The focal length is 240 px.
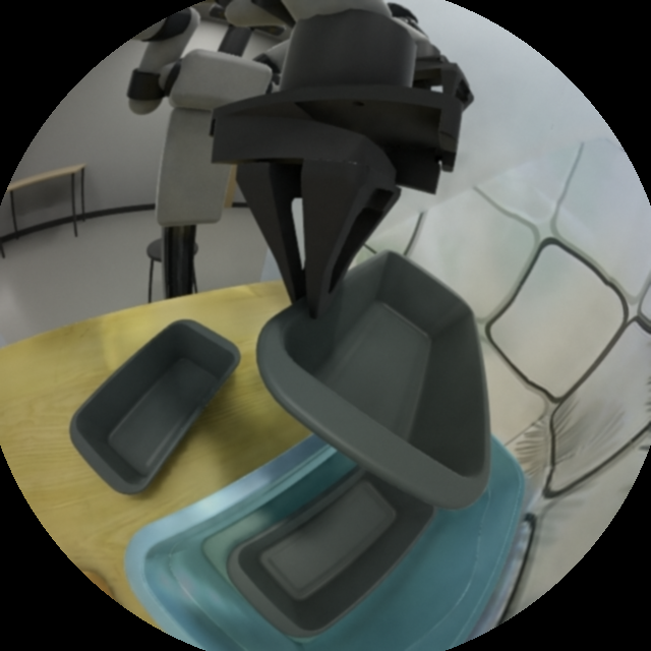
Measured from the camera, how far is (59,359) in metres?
0.215

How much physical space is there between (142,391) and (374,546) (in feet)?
1.230

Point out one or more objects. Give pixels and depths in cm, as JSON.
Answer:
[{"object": "dark grey loaf pan", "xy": [428, 368], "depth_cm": 21.4}]

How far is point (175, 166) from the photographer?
0.349 metres

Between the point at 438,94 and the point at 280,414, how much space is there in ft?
1.207

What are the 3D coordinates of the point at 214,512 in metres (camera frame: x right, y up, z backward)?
(-0.060, -0.101, -0.091)

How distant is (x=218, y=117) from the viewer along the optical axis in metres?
0.065

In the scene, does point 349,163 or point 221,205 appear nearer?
point 349,163

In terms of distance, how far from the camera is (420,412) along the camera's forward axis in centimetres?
16.5

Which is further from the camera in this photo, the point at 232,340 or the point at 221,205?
the point at 221,205

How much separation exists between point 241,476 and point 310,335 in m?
0.235

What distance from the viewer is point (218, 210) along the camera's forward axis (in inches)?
19.35

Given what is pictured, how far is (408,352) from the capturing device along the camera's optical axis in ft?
0.743

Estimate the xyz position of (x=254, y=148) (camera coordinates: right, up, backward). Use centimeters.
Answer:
(-2.6, 6.5, -6.8)

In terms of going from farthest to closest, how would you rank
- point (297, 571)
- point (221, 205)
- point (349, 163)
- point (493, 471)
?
point (221, 205)
point (493, 471)
point (297, 571)
point (349, 163)

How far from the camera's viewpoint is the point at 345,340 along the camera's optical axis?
0.663 feet

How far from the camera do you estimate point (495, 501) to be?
0.168 meters

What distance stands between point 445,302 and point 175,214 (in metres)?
0.555
